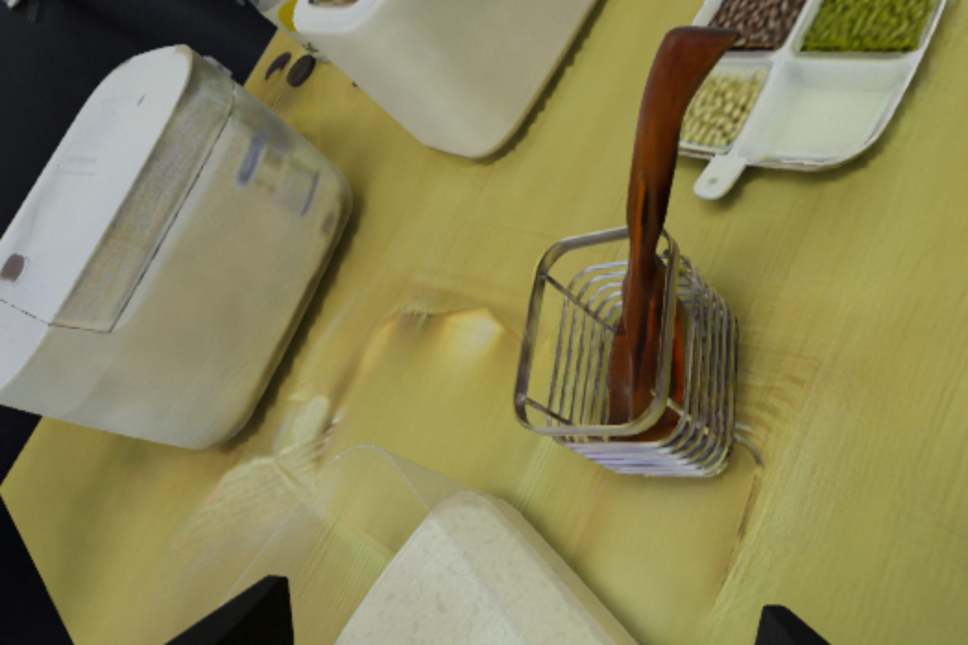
- sideways and vertical correction to aim the gripper at the brown wooden spoon at 686,60?
A) 4.8 cm left, then 7.4 cm down B) 4.8 cm left, then 7.4 cm up C) 4.8 cm right, then 7.4 cm up D) 4.8 cm right, then 7.4 cm down
- C
- So is the silver wire utensil holder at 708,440 left of the fingers, or right of them?
A) right B) left
- A
- can u tell if the white divided dish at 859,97 is left or right of gripper
A) left B) right
- B
- Up or down, and how much, to bring the fingers in line with the white divided dish in the wrist camera picture?
A) 4.9 cm up B) 4.9 cm down
- A
- How far ahead of the fingertips, in the direction they point, is the brown wooden spoon at 686,60?
A) 27.8 cm B) 16.7 cm C) 6.0 cm D) 10.0 cm
- B
